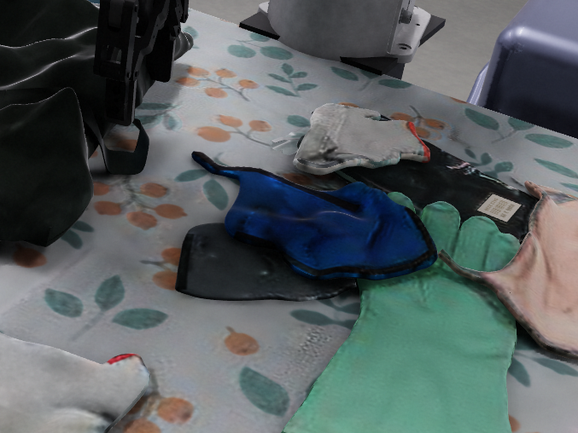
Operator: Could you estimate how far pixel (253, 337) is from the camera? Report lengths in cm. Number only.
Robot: 62.3
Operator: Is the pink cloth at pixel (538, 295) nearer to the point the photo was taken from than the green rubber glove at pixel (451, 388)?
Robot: No
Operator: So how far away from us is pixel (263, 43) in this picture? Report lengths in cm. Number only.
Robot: 103.3
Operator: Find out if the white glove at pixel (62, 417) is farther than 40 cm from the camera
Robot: Yes
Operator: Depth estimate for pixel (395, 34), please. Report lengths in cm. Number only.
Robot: 106.9
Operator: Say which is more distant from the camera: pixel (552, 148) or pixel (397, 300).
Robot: pixel (552, 148)
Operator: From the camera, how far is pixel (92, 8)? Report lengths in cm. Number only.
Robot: 84.7
